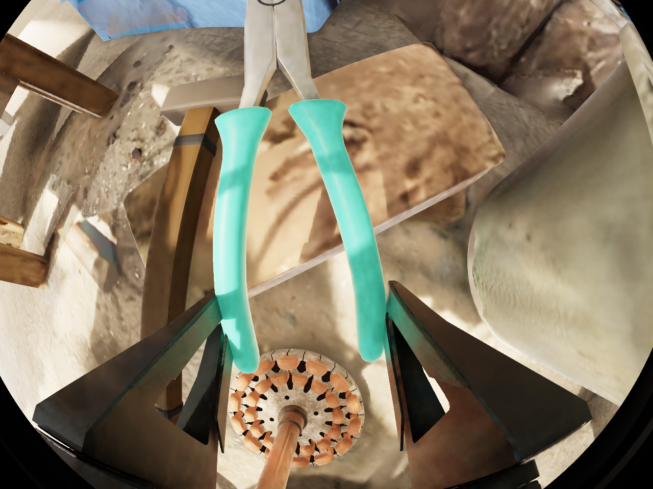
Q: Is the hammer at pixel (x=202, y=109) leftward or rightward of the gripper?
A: left
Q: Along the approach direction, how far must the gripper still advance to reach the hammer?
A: about 0.107 meters
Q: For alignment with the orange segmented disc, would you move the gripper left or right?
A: left
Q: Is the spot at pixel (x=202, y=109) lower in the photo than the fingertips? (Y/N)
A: N
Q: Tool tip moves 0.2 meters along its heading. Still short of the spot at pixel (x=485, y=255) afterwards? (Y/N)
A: N
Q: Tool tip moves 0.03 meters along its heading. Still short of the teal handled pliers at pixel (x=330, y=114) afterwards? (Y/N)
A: N
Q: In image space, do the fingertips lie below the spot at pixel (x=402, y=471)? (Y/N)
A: N
